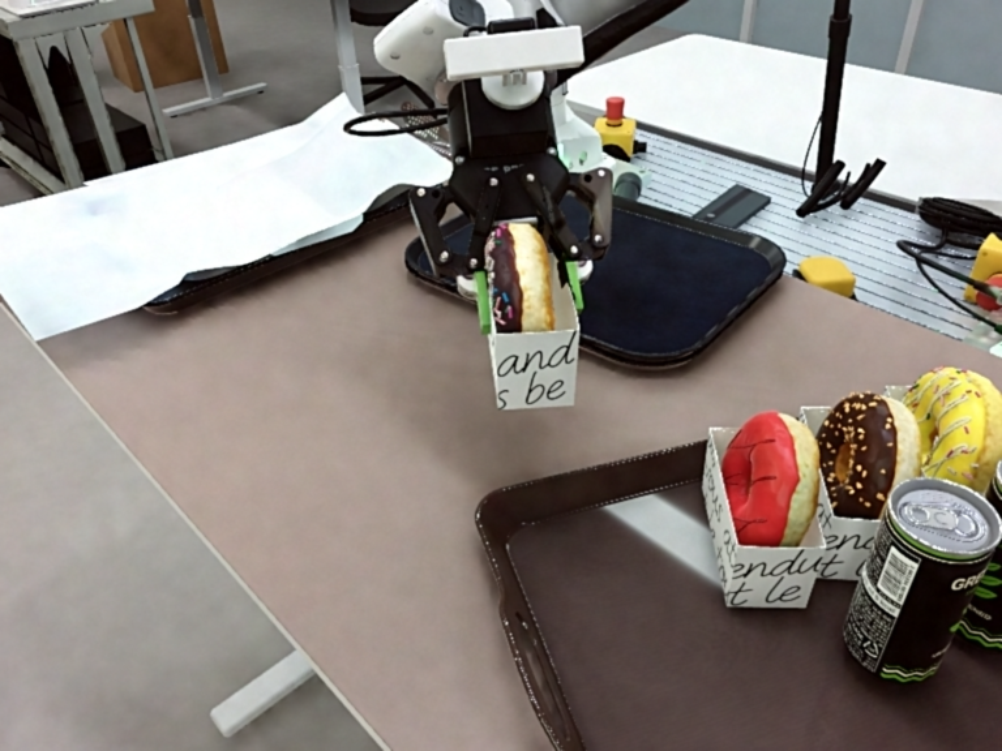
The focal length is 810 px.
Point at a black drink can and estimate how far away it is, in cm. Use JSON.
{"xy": [908, 566], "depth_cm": 40.7}
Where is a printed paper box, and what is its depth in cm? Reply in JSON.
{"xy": [754, 571], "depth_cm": 48.9}
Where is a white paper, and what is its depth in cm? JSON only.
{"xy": [269, 201], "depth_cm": 100.7}
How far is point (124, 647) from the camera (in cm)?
155.2
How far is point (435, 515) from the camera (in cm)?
58.9
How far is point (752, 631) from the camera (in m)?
0.497
